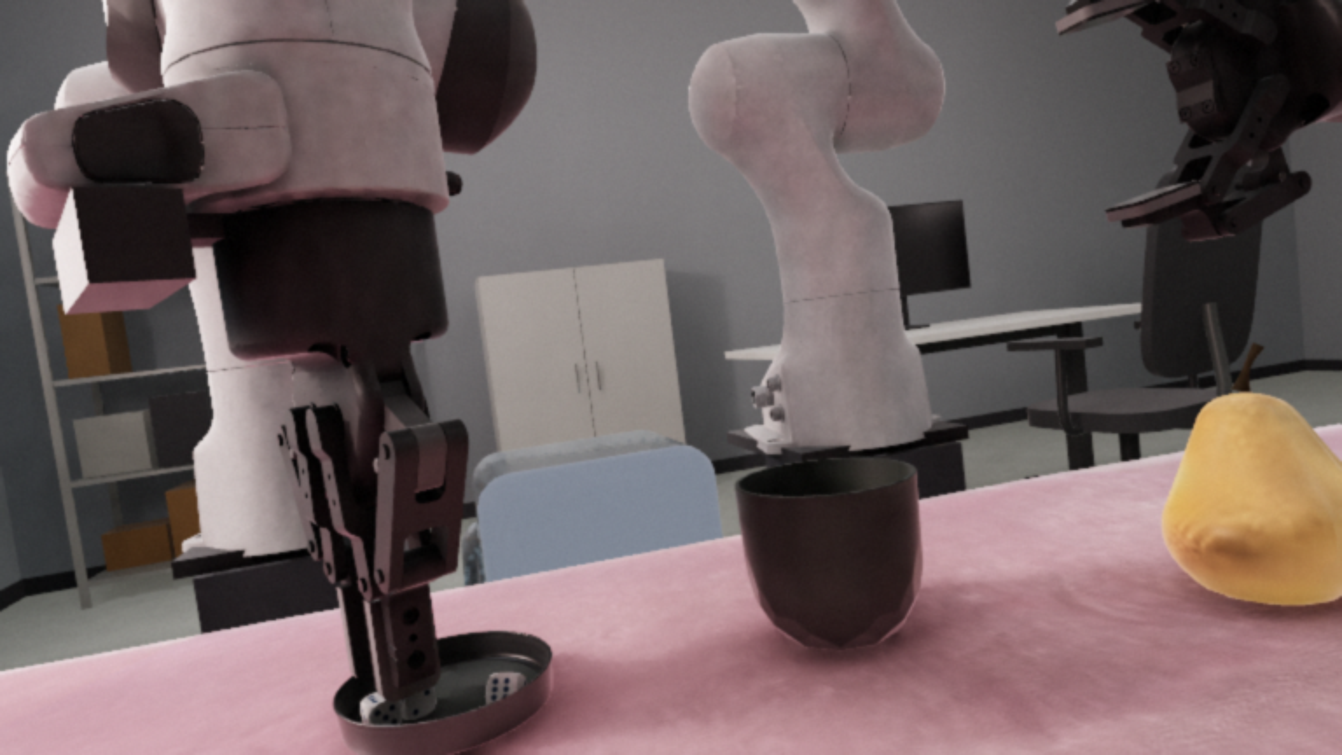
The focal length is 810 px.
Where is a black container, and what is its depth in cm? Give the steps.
Position in the image: (844, 551)
Edges: (746, 561), (922, 547)
Span in the image = sqrt((922 - 746)^2 + (561 - 547)^2) = 177 px
True span: about 7.0 cm
Distance from the camera = focal length * true span / span in the image = 810 * 7.0 / 177 = 32.0 cm
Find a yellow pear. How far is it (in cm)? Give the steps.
Position in the image: (1231, 514)
Edges: (1252, 393), (1252, 600)
Span in the image = 600 - 393 = 207 px
True span: about 8.2 cm
Distance from the camera = focal length * true span / span in the image = 810 * 8.2 / 207 = 32.1 cm
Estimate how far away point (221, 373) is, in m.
0.609
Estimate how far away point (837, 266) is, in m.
0.728
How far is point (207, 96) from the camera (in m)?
0.238
